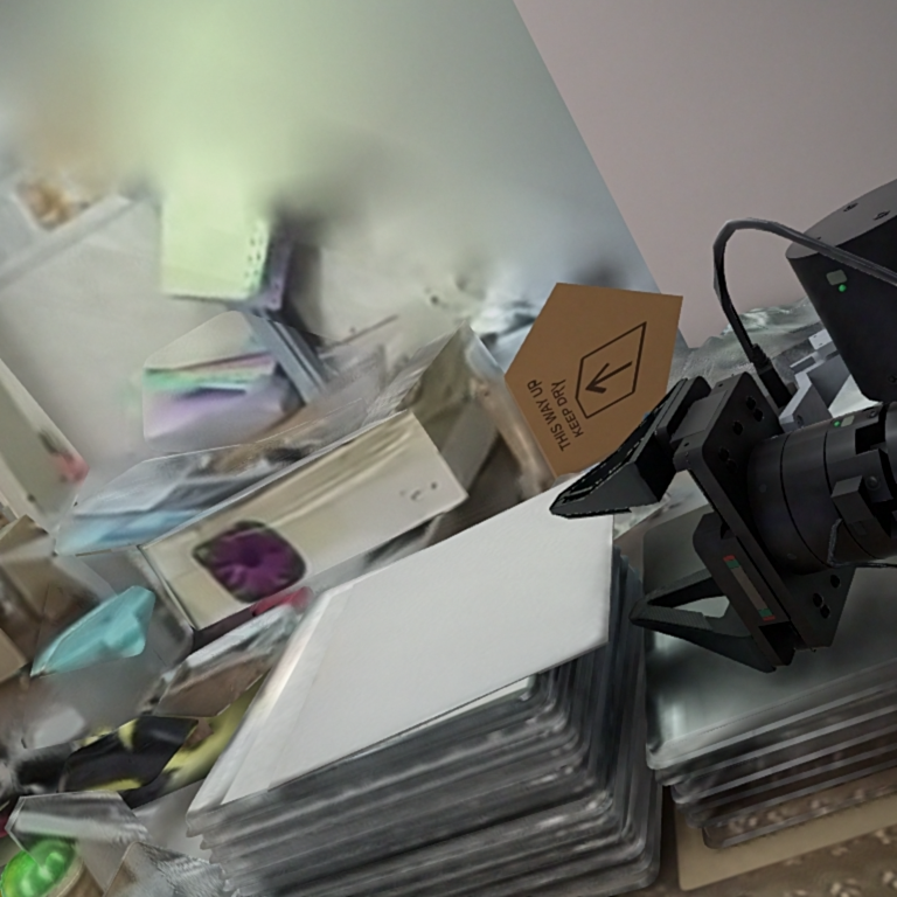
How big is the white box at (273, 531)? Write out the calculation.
Actual span ≈ 24.4 cm
Opposite edges: (163, 585), (440, 452)
Apparent span = √((440 - 163)² + (585 - 452)²) = 307 px
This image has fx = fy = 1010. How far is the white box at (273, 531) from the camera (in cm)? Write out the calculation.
Distance from the camera = focal length × actual span / apparent span = 1010 × 24.4 / 307 = 80.3 cm
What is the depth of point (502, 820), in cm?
44.3
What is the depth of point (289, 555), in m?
0.78
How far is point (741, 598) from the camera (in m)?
0.41
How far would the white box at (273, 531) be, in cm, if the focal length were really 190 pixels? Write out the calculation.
Distance from the camera = focal length × actual span / apparent span = 190 × 24.4 / 307 = 15.1 cm
